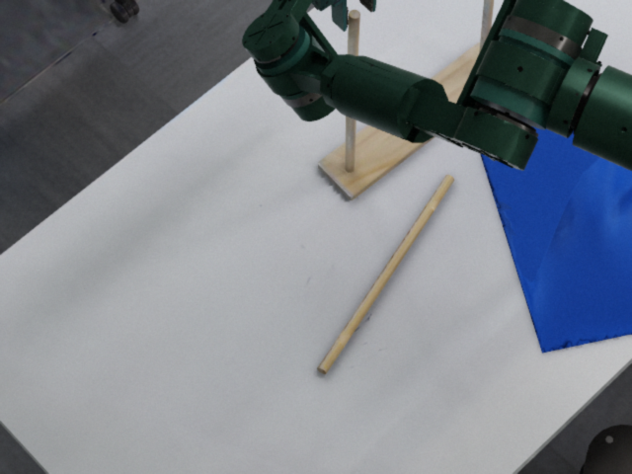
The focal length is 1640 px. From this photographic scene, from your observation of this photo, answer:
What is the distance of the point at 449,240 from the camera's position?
8.014 feet

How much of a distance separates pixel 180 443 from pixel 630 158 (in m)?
0.99

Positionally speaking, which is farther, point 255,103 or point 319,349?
point 255,103

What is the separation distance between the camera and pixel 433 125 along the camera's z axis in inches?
62.94

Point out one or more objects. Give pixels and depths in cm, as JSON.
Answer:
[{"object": "wooden rod", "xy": [351, 324], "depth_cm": 236.3}]

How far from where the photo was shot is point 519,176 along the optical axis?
8.163 ft

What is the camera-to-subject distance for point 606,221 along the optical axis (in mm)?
2448

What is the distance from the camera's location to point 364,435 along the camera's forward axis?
2.30 metres

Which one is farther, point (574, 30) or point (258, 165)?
point (258, 165)

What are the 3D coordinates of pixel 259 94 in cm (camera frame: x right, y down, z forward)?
(-8.9, -22.3, 257.1)

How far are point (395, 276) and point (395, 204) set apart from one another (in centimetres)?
12.0

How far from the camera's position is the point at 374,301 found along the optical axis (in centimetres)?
239.8

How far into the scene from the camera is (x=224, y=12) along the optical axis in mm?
3559

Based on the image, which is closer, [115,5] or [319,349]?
[319,349]

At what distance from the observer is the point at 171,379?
2.35 metres

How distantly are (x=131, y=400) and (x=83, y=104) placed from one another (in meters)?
1.25

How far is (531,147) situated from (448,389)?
33.10 inches

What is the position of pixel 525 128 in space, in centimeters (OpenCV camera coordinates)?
(19.5, -10.1, 153.1)
